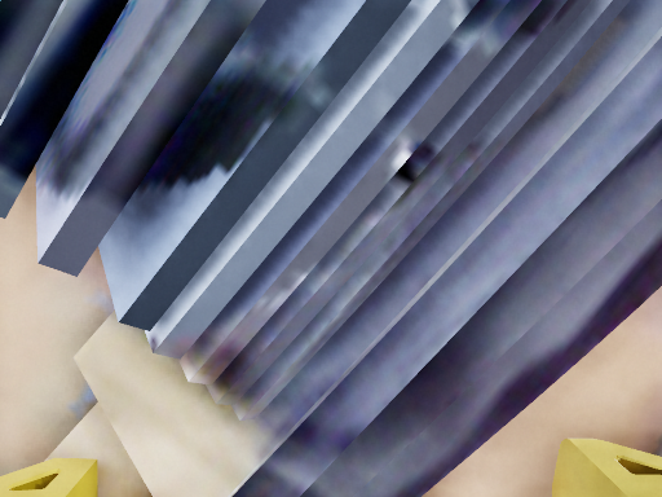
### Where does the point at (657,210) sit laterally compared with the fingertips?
Probably 1.9 in right.

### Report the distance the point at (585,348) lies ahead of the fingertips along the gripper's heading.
I'd say 0.3 in.

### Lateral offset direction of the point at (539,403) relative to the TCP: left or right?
The answer is right.

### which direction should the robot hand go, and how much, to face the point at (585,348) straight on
1.5 in right and 0.7 in up, then it's aligned.

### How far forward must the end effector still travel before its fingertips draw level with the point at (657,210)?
0.6 in or so.

